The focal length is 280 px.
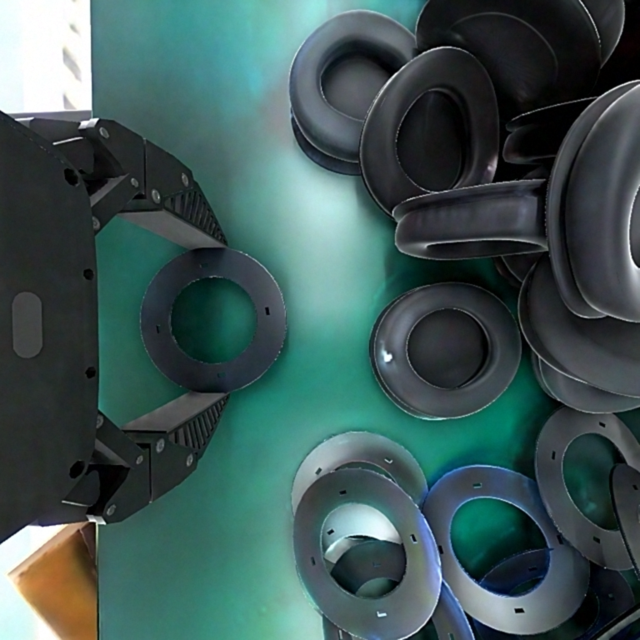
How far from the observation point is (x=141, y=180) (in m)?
0.11

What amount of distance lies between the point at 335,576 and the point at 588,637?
0.543 feet

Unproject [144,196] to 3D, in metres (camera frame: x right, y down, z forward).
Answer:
(-0.070, -0.049, 0.110)

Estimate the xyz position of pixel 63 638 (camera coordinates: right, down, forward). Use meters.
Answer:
(-0.586, 0.728, 0.633)

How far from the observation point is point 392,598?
0.17 m

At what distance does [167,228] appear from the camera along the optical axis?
14.4 centimetres

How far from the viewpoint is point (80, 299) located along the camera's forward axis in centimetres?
6.6

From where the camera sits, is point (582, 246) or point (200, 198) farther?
point (200, 198)

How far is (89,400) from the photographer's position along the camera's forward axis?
69 mm

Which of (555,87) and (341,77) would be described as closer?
(555,87)

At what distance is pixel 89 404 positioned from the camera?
69 millimetres

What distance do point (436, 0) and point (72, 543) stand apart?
4.059 ft

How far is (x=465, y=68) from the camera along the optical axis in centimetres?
15.4

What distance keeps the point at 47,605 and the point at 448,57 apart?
1183 millimetres

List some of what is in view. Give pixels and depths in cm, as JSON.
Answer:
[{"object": "black ear cushion", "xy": [471, 220], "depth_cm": 12.1}, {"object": "dark grey flat ring", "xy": [154, 346], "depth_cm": 18.2}]

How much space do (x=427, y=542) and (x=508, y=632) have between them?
7.5cm

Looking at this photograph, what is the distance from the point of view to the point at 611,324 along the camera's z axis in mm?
142

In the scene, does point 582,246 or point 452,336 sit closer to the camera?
point 582,246
